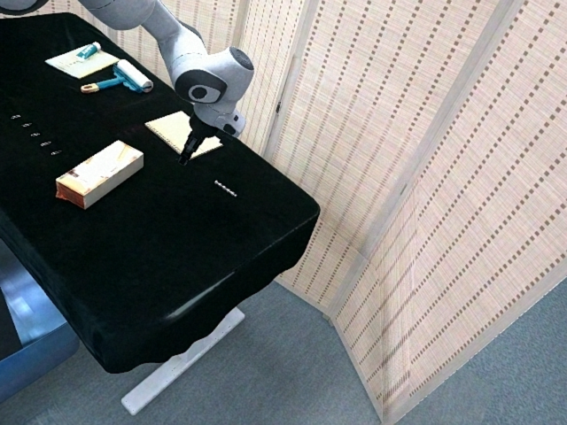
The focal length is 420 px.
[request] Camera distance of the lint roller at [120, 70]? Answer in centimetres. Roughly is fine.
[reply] Approximately 149 cm.
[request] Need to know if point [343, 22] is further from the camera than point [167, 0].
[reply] No.
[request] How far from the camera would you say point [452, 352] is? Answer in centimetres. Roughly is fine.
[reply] Approximately 124 cm.
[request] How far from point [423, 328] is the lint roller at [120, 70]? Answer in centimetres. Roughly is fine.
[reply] Approximately 135 cm.
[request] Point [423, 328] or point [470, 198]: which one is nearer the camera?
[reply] Point [470, 198].
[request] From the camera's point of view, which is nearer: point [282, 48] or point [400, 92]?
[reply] Point [400, 92].
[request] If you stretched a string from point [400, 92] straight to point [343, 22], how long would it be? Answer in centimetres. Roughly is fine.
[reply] Approximately 26 cm.
